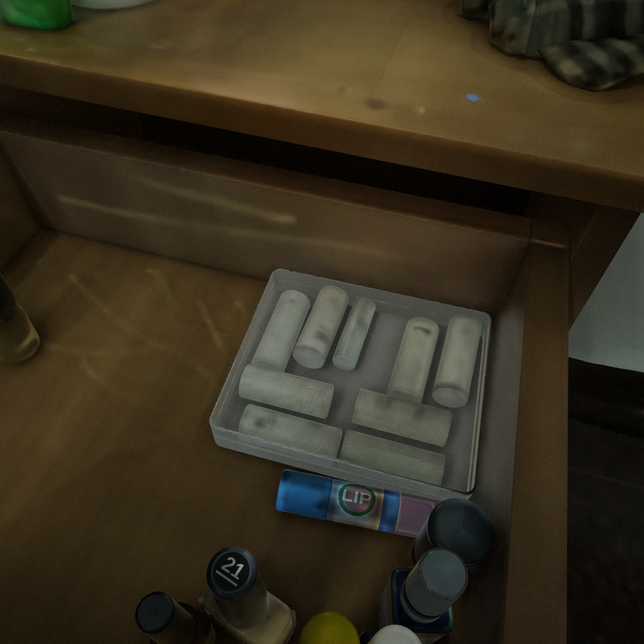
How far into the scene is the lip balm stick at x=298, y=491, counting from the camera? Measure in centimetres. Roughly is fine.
23 centimeters

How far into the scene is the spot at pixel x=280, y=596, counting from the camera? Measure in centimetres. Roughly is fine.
22 centimeters

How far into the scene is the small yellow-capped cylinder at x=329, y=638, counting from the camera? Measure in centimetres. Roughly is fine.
15 centimeters

